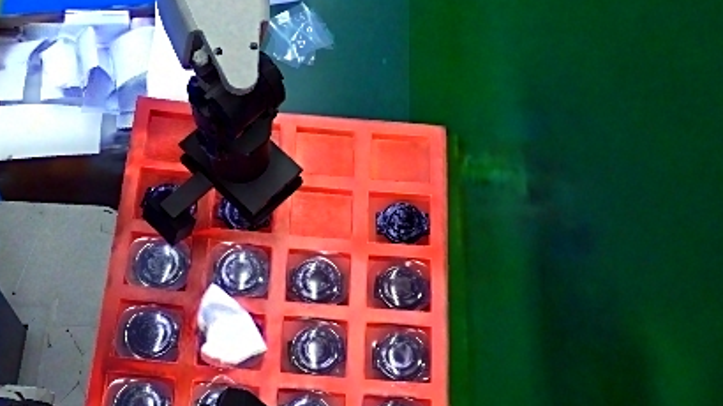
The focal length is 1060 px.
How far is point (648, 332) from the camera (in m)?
1.077
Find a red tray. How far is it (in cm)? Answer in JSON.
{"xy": [392, 165], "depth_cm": 115.1}
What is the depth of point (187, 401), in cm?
99.5
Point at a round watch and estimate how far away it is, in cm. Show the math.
Position in the image: (406, 278)
Edge pixels: (366, 283), (432, 283)
Apparent size = 432 - 366 = 66 px
Physical size ≈ 6.6 cm
Depth = focal length × physical size / apparent size = 1060 × 6.6 / 66 = 106.0 cm
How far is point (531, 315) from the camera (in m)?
1.082
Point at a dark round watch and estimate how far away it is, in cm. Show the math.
Position in the image: (409, 219)
Edge pixels: (376, 223), (428, 223)
Apparent size = 428 - 376 = 52 px
Physical size ≈ 5.5 cm
Depth = focal length × physical size / apparent size = 1060 × 5.5 / 52 = 112.1 cm
